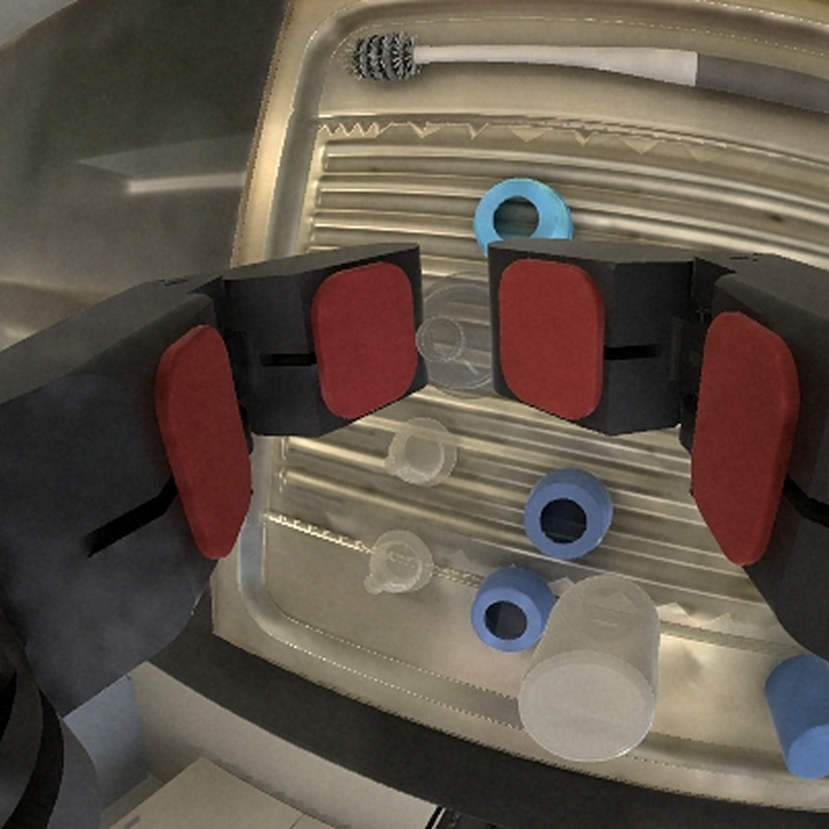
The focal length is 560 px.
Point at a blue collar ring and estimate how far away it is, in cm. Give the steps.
Pixel: (498, 607)
Opposite edges: (495, 649), (526, 569)
Apparent size = sqrt((526 - 495)**2 + (649 - 569)**2) = 86 px
Actual size ~ 4.7 cm
Distance from the camera = focal length * actual size / apparent size = 560 * 4.7 / 86 = 30.6 cm
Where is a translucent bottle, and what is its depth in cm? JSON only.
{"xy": [607, 630], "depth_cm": 20.3}
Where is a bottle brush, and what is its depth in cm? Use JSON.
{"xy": [694, 70], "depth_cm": 22.6}
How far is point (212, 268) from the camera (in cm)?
32.7
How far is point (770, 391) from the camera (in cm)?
6.3
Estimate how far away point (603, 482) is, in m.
0.28
